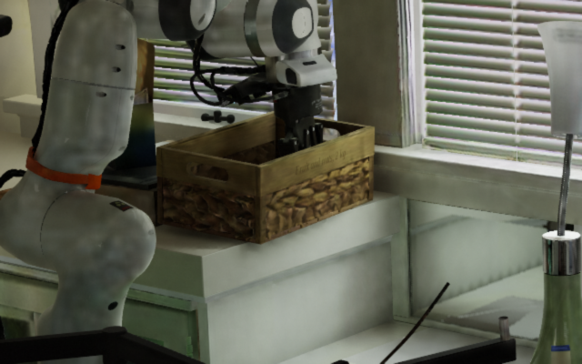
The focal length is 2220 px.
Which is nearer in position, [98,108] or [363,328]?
[98,108]

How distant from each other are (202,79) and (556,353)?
738mm

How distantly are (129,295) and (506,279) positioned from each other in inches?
22.65

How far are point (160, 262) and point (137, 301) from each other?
0.355 ft

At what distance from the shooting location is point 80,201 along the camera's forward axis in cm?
282.8

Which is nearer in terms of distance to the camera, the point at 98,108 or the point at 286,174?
the point at 98,108

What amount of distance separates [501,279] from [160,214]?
53.3 centimetres

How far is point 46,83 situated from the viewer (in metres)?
2.899

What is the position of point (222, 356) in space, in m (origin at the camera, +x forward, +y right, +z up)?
(3.271, -0.101, -0.256)

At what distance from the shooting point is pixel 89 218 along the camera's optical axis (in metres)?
2.794

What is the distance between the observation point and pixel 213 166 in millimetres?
3254

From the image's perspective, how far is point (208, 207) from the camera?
3.280 m

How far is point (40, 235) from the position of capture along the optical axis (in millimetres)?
2843

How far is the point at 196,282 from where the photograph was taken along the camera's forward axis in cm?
319.7

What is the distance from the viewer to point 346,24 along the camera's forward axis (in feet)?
11.487

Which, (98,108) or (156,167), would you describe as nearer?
(98,108)

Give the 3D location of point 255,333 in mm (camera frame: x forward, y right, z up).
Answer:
(3321, -52, -226)
